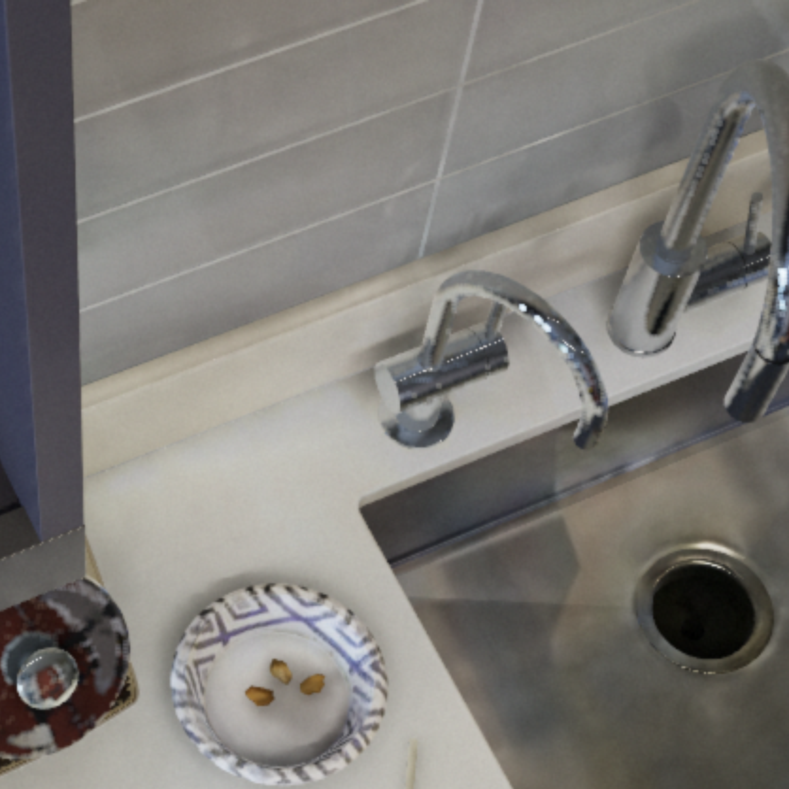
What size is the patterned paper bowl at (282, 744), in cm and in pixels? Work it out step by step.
Physical size ≈ 15.0 cm
Opposite edges: (172, 684), (388, 684)
Apparent size = 388 - 172 = 216 px
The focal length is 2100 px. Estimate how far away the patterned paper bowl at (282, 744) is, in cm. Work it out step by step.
Depth = focal length · physical size / apparent size = 2100 · 15.0 / 216 = 145.8 cm
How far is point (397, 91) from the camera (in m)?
1.33
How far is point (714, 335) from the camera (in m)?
1.64
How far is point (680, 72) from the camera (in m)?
1.47
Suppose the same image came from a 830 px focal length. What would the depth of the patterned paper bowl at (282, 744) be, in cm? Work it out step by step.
Depth = focal length · physical size / apparent size = 830 · 15.0 / 216 = 57.6 cm
